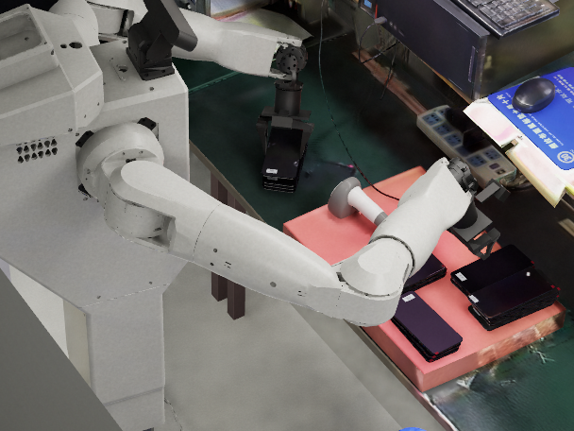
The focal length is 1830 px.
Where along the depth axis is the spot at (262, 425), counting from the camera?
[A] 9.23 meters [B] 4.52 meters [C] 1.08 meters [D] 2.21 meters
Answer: [B]
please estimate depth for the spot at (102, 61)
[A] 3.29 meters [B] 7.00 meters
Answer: [A]
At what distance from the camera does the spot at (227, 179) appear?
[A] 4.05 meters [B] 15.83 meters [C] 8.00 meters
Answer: [A]
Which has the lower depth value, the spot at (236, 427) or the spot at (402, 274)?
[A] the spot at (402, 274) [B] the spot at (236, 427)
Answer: [A]
